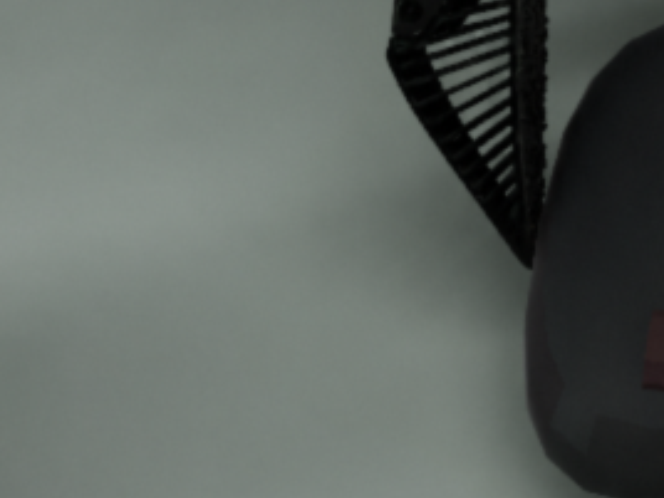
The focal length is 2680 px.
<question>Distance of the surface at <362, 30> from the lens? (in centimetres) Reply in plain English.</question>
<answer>Depth: 61.1 cm.</answer>
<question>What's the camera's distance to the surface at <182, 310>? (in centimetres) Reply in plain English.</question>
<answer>Around 56.5 cm.</answer>
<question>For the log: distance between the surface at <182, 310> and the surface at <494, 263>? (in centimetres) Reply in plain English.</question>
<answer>Around 6.6 cm.</answer>
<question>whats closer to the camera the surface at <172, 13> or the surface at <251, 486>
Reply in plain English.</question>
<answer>The surface at <251, 486> is closer to the camera.</answer>
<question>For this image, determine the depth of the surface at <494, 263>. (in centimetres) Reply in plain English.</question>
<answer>Close to 56.3 cm.</answer>
